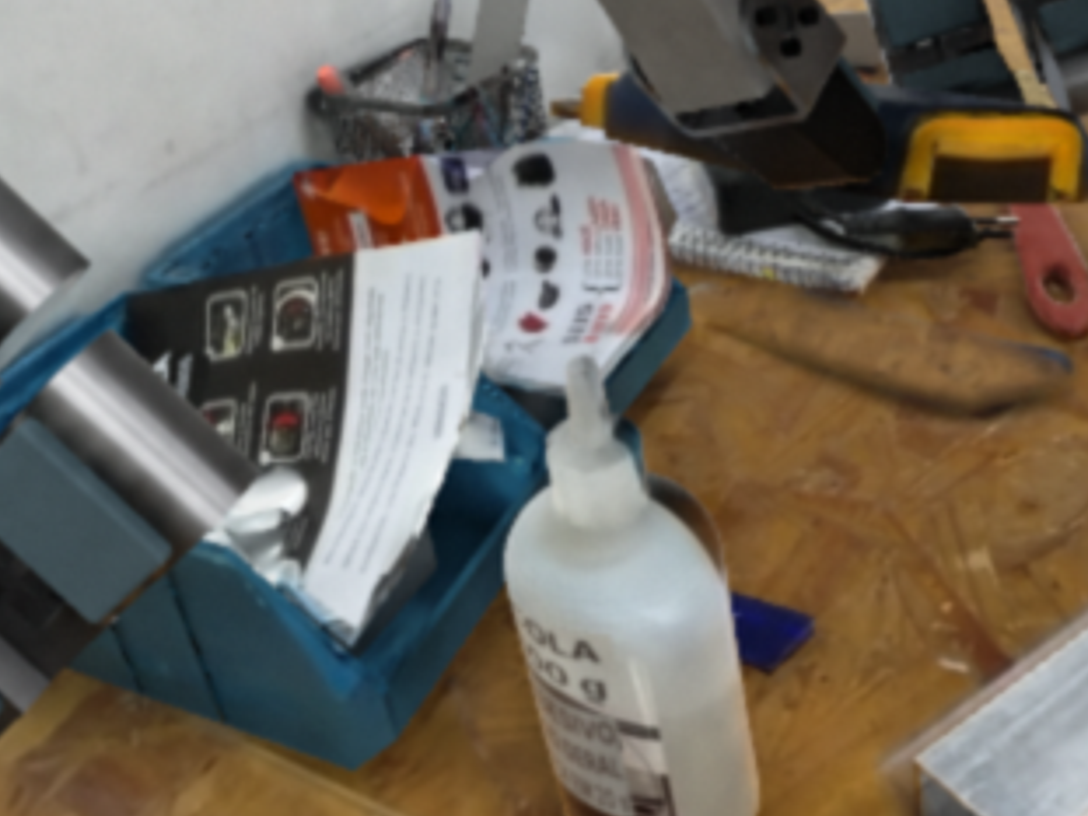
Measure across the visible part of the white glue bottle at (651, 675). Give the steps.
Real size ≈ 4.6 cm
Edges: (535, 694), (737, 662)
Size in pixels = √((737 - 535)² + (694 - 662)²) = 205 px
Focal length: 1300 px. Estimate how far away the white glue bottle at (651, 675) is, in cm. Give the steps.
Distance from the camera = focal length × real size / size in pixels = 1300 × 4.6 / 205 = 29.2 cm
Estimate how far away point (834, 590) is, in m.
0.385
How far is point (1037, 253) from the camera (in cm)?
51.9
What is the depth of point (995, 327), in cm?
49.0
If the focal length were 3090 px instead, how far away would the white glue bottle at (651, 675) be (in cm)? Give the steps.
Distance from the camera = focal length × real size / size in pixels = 3090 × 4.6 / 205 = 69.3 cm
